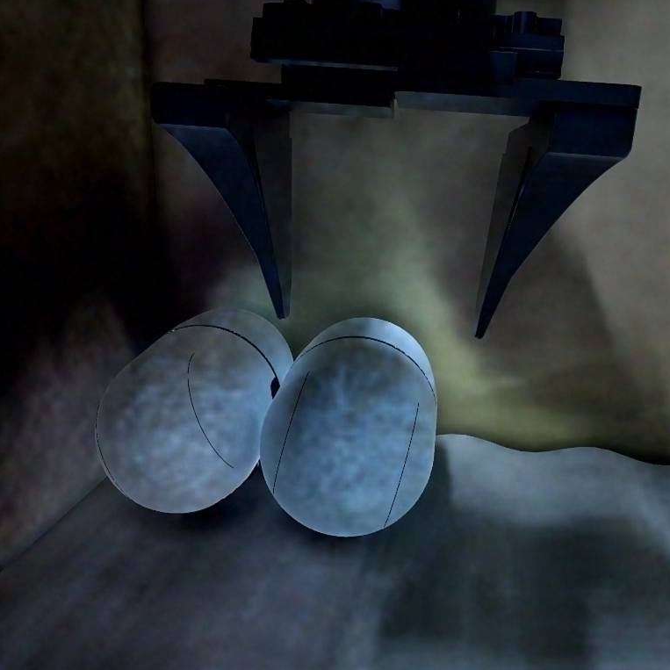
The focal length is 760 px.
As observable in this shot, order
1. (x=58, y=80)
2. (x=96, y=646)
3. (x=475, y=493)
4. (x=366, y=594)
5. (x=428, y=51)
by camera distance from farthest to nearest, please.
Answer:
(x=475, y=493), (x=58, y=80), (x=366, y=594), (x=96, y=646), (x=428, y=51)

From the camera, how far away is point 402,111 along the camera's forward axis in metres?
0.345

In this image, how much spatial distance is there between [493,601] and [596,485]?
10.1 centimetres

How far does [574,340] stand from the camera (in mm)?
369

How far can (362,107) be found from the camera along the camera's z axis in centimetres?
24.8

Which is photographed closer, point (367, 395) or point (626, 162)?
point (367, 395)

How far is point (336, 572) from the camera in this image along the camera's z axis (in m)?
0.283

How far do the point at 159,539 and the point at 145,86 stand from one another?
8.06 inches

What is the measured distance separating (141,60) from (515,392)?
239 mm

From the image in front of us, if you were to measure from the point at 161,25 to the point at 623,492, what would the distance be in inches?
11.62

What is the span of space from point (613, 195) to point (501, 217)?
0.116 m

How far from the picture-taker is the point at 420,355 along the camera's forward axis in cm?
33.3

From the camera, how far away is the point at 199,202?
0.372 m

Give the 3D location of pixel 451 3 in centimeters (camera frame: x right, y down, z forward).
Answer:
(3.2, -9.1, 20.8)

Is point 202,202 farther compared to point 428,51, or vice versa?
point 202,202

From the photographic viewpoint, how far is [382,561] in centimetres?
28.6

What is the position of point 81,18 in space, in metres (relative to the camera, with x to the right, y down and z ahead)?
(-0.104, -0.129, 0.310)

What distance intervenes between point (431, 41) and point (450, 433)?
238 mm

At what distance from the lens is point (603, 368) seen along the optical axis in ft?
1.216

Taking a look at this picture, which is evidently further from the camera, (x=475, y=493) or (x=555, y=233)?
(x=555, y=233)

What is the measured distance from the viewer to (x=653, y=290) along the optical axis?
1.170ft

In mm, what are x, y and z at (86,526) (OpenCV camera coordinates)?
(-100, 77, 305)

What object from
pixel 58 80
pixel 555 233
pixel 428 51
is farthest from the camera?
pixel 555 233
